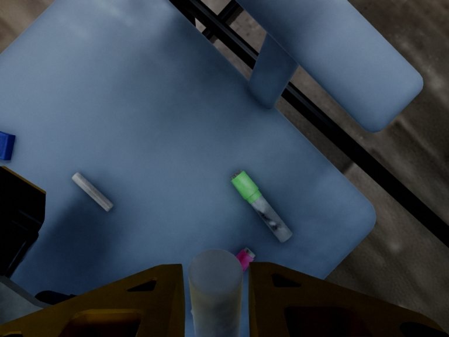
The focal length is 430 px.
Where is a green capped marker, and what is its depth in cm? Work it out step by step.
Pixel: (273, 222)
Opposite edges: (256, 200), (287, 239)
Size in pixels = sqrt((287 - 256)^2 + (239 - 200)^2) = 50 px
Physical size ≈ 5.7 cm
Depth = focal length * physical size / size in pixels = 430 * 5.7 / 50 = 49.0 cm
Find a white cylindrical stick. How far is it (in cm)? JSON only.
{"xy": [216, 286], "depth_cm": 7.7}
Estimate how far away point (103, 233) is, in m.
0.49
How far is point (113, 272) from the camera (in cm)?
49.4
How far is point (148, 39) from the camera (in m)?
0.50
